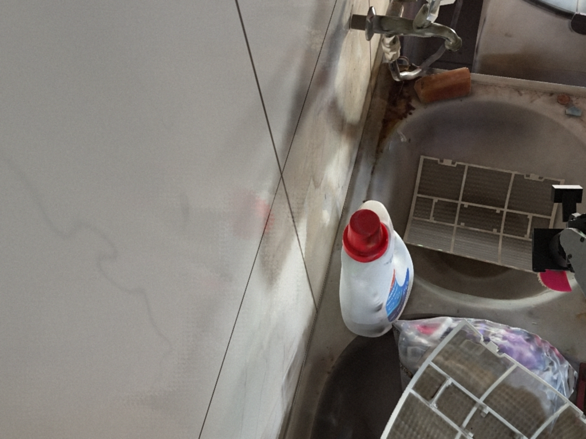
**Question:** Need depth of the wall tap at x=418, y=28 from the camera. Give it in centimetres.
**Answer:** 96.9 centimetres

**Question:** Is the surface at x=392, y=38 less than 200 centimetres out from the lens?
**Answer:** Yes

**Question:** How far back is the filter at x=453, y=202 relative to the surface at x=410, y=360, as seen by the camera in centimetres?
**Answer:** 34.4 centimetres

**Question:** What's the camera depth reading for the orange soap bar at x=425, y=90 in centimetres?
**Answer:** 132.8 centimetres

